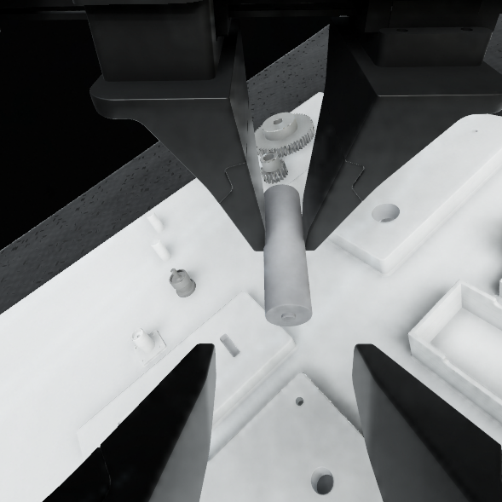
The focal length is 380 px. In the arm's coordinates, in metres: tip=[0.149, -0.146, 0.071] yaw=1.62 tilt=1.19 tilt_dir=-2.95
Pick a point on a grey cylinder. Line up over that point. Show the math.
Grey cylinder: pixel (286, 224)
Where the gripper would land: (358, 486)
Gap right in the picture ≈ 0.003 m
Gap up in the picture ≈ 0.051 m
Picture right, in the arm's axes = (cos(yaw), sin(yaw)) = (cos(1.62), sin(1.62)) = (-0.049, 0.999)
Picture up, in the arm's axes = (-sin(yaw), cos(yaw)) = (-0.999, -0.049)
Move = gap right × picture right + gap up × picture up = 0.003 × (-0.049, 0.999) + 0.051 × (-0.999, -0.049) = (-0.051, 0.000) m
Goal = tip + move = (0.149, -0.146) + (-0.051, 0.000) = (0.098, -0.146) m
Distance to move = √((-0.051)² + 0.000²) = 0.051 m
Lined up before moving (within 0.02 m)? 0.051 ≥ 0.02, so no
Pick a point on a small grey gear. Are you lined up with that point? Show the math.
Small grey gear: pixel (269, 168)
Where the gripper would land: (358, 486)
Gap right in the picture ≈ -0.028 m
Gap up in the picture ≈ 0.220 m
Picture right, in the arm's axes = (cos(yaw), sin(yaw)) = (cos(1.62), sin(1.62)) = (-0.049, 0.999)
Picture up, in the arm's axes = (-sin(yaw), cos(yaw)) = (-0.999, -0.049)
Move = gap right × picture right + gap up × picture up = -0.028 × (-0.049, 0.999) + 0.220 × (-0.999, -0.049) = (-0.218, -0.039) m
Goal = tip + move = (0.149, -0.146) + (-0.218, -0.039) = (-0.069, -0.185) m
Distance to move = √((-0.218)² + (-0.039)²) = 0.221 m
Lined up (within 0.02 m)? 0.221 ≥ 0.02, so no
